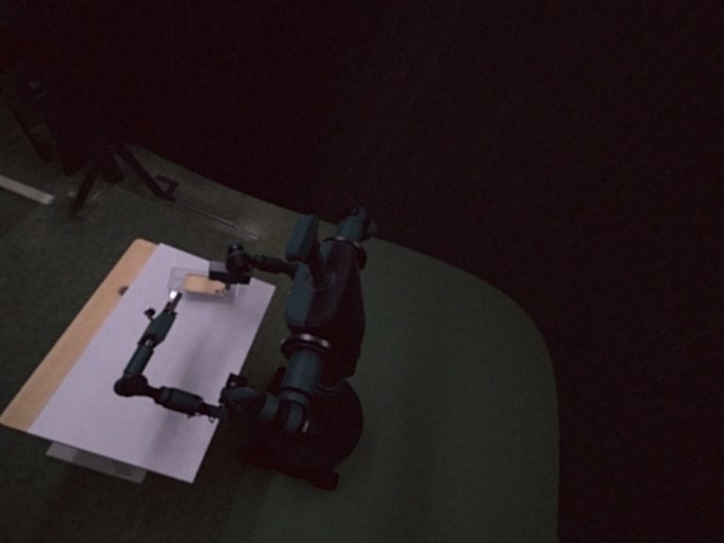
[request] camera to the phone case at (203, 285) distance pls
Give it in meters. Digits only.
[reply] 1.71
[request] Could you estimate how far point (340, 262) is from the camera, in meters? Digits only.
[reply] 1.31
[request] Find the difference in distance from the camera, point (358, 403) versus point (214, 275). Give it in meters. Digits only.
[reply] 0.54
